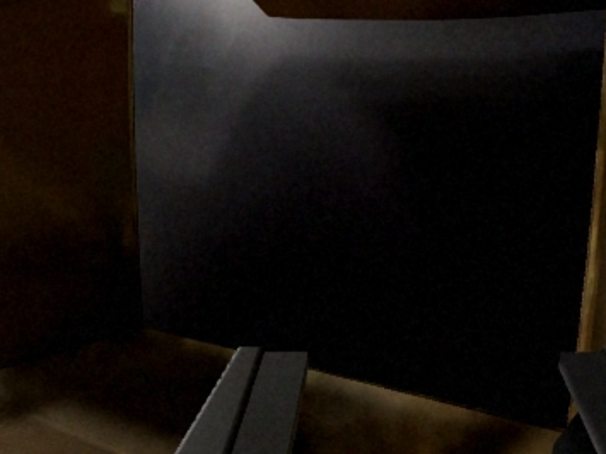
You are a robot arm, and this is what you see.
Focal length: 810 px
Quick one: depth of point <29, 16>?
A: 41 centimetres B: 60 centimetres
B
How far off is point <149, 442> from point <116, 294>?
A: 8 centimetres B: 23 centimetres C: 14 centimetres
B
is point <135, 393> closer than 30 centimetres to the camera
A: No B: Yes
A
So how far away from us is point <502, 434> in this picture?
A: 94 centimetres B: 46 centimetres C: 191 centimetres
B
